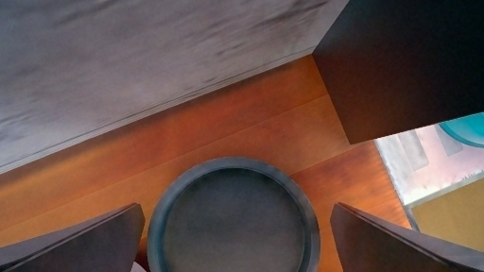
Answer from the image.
* **side offset from the gripper to pixel (163, 84):** 0.026 m to the left
* **pixel (212, 154) from gripper fingertips:** 0.038 m
* **pixel (481, 226) side relative to gripper (left/right):** Right
